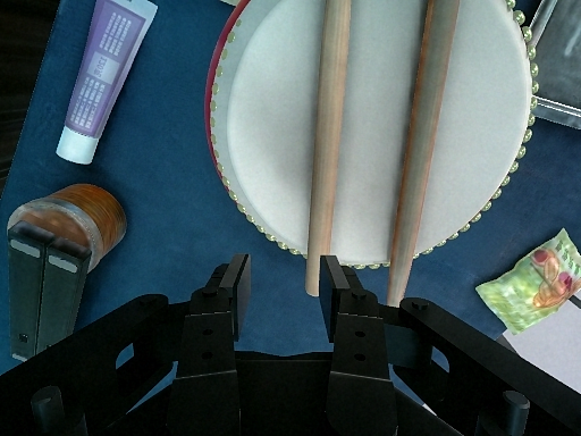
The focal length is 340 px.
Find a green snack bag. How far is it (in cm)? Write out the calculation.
Pixel: (537, 296)
Edges: (520, 260), (555, 312)
Span in pixels = √((555 − 520)² + (312 − 260)²) = 63 px
Real span ≈ 7.0 cm
Depth = focal length × real span / span in pixels = 340 × 7.0 / 63 = 37.8 cm
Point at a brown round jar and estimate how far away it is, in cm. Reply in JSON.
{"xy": [111, 210], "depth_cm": 35.2}
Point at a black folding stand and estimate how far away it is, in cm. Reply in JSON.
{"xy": [32, 294], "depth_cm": 32.7}
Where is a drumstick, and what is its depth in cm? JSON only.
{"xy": [428, 77], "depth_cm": 18.9}
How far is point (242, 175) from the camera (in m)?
0.227
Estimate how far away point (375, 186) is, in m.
0.228
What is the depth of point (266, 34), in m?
0.197
